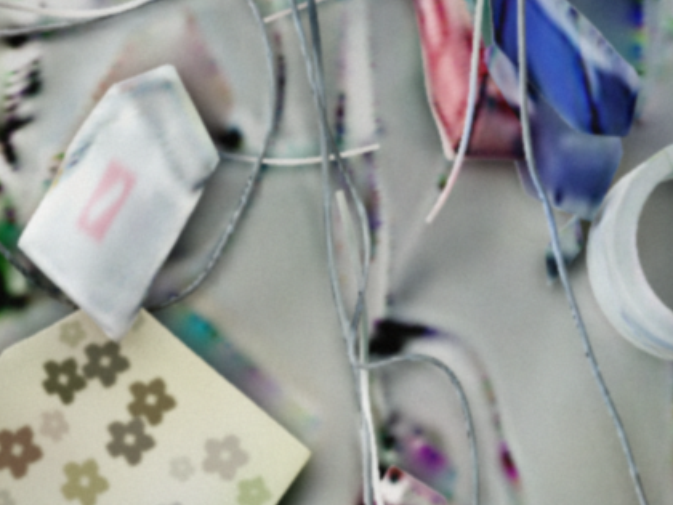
[request] Please tell me the depth of the point at x=556, y=16 as seen from the camera. Measure in centimeters. A rough figure will do. Tell me briefly.
[reply] Maybe 103 centimeters.
[request] Need depth of the flower print card at x=95, y=494 from the camera. Measure in centimeters. A rough figure will do. Tell me briefly.
[reply] 101 centimeters from the camera.
[request] How far away from the viewer does the small white packet at x=143, y=197 sit, in centimeters? A rough figure will do. Tell me briefly.
[reply] Roughly 103 centimeters.
[request] Tell me the distance between the camera and the point at x=101, y=225. Measure in centimeters. A rough figure will do. Answer in a sentence.
[reply] I'd say 102 centimeters.
[request] How far is the point at x=77, y=470 from where the picture was taken, in centimeters? A rough figure will do. Answer in a sentence.
[reply] It's 101 centimeters away.
[request] Could you tell me how far apart the point at x=119, y=286 and the flower print card at x=95, y=494 really are, in centimeters? A rough figure will do. Tell me briefly.
[reply] Roughly 9 centimeters.
[request] What distance is the point at x=265, y=428 from the camera at, in centimeters? A rough figure will do. Tell me briefly.
[reply] Approximately 103 centimeters.
[request] Between the point at x=265, y=428 and the small white packet at x=143, y=197, how far is it, in centimeters? A rough figure will do. Tell me briefly.
[reply] Close to 12 centimeters.
